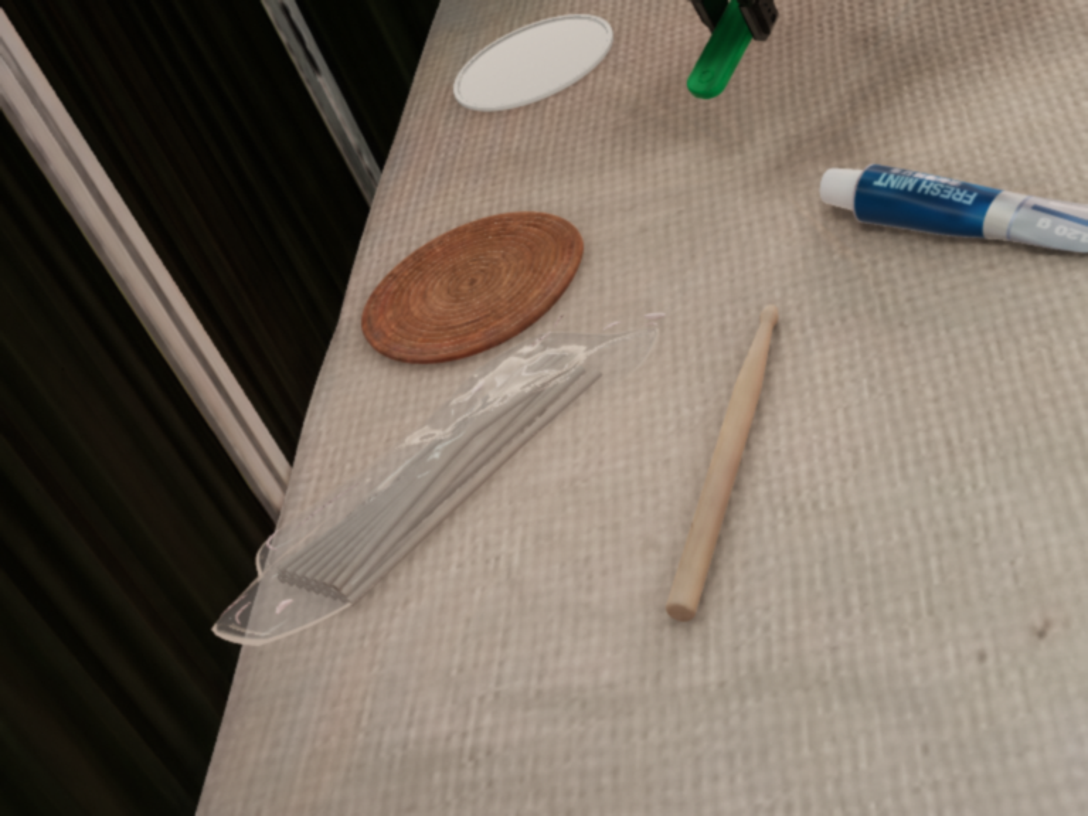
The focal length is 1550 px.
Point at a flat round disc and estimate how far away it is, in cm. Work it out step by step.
Position in the image: (584, 37)
Edges: (454, 96), (611, 29)
Apparent size = sqrt((611 - 454)^2 + (96 - 29)^2) = 171 px
Actual size: about 14.5 cm
Depth = focal length * actual size / apparent size = 1550 * 14.5 / 171 = 131.4 cm
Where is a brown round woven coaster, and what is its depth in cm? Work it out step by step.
Position in the image: (435, 312)
Edges: (367, 341), (580, 234)
Apparent size = sqrt((580 - 367)^2 + (341 - 234)^2) = 238 px
Actual size: about 16.5 cm
Depth = focal length * actual size / apparent size = 1550 * 16.5 / 238 = 107.5 cm
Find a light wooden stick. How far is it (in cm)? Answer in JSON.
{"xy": [714, 517], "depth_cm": 80.3}
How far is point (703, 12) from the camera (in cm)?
105.3
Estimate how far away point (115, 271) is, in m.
1.091
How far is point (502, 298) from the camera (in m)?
1.049
